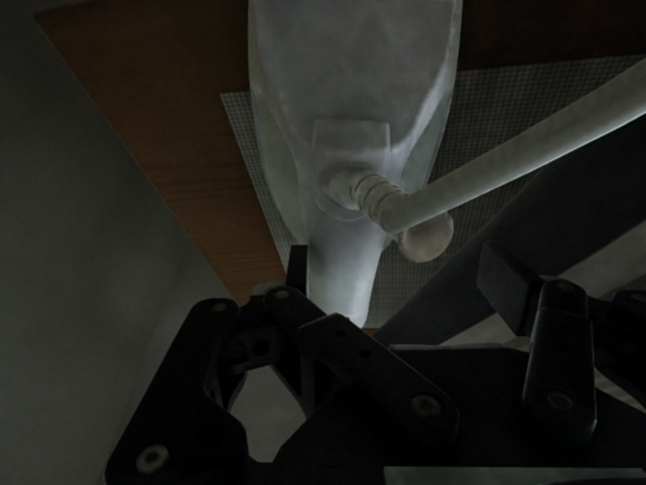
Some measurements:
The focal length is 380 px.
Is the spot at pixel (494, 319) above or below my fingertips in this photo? below
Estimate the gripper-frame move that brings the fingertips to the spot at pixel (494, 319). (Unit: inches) 2.5 right, 1.9 down, 0.7 forward
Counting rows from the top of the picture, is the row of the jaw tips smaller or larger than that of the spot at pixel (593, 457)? smaller
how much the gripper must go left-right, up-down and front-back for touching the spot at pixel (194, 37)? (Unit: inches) 4.1 left, 3.7 up, 3.9 forward
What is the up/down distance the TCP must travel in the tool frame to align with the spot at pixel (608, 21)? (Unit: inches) 3.9 up
